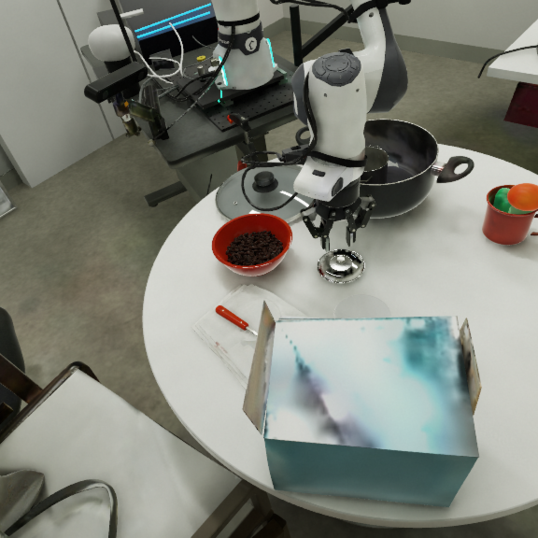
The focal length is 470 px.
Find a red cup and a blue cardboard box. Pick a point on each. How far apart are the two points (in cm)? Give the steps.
Red cup: pixel (517, 225), depth: about 86.3 cm
Blue cardboard box: pixel (349, 426), depth: about 53.5 cm
Offset in the image plane: about 45.7 cm
Depth offset = 86.3 - 53.5 = 32.8 cm
Total distance = sqrt(offset in the image plane^2 + depth offset^2) = sqrt(45.7^2 + 32.8^2) = 56.3 cm
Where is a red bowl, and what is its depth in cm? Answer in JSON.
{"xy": [225, 232], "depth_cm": 98.3}
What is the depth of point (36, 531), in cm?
83.9
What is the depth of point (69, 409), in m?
0.967
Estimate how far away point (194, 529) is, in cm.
76.9
